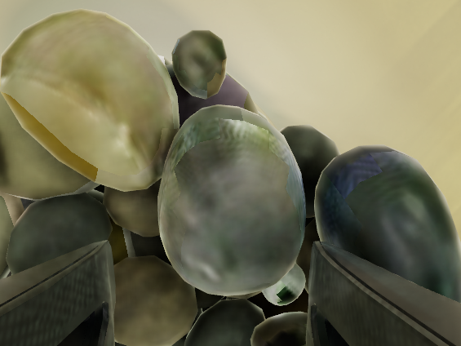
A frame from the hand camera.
(1) Robot, how far forward along the gripper's pointing direction is the tan pebble near 108,138 from your fingertips (m)? Round it.
Solution: About 0.01 m.
(2) How far is the surface at 117,69 from me, looking through this camera (m)? Round it.
Solution: About 0.08 m.
(3) Which way and how far, horizontally and vertically, to line the fingers up with the surface at 117,69 (m)? Round it.
Solution: 0.02 m to the left; 0.04 m up.
(4) left/right distance from the fingertips to the tan pebble near 108,138
In m, please. Round it.
Solution: 0.02 m to the left.
